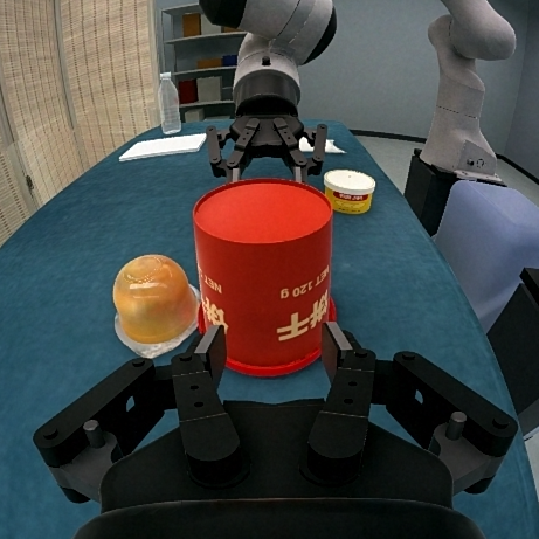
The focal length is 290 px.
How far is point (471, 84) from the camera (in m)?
0.424
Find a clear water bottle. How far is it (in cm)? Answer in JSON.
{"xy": [168, 119], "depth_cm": 78.6}
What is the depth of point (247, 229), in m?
0.169
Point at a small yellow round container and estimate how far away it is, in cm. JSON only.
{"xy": [341, 200], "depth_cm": 39.1}
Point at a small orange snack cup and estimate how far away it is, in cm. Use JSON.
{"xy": [151, 299], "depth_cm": 21.5}
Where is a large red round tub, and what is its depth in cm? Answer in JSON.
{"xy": [281, 320], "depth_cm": 18.7}
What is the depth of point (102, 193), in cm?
48.6
